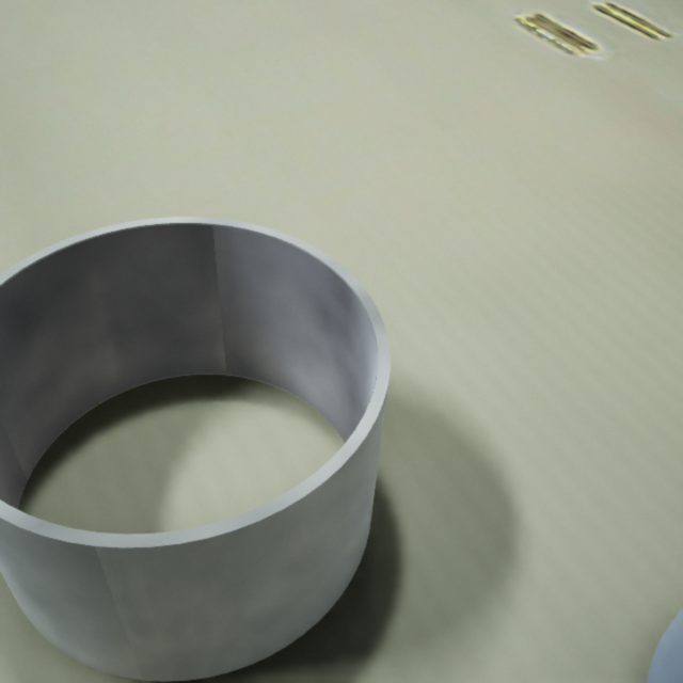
* **closer to viewer the spot at 152,607 vs the empty tape core located at 140,327:** spot at 152,607
* **the spot at 221,301-the spot at 679,673 closer to camera:** spot at 679,673
* **sensor-to-spot at 111,235 distance (mm):** 159
* **estimated depth of the spot at 127,544 (mm):** 107
* **the spot at 61,539 depth from viewpoint (mm):** 107
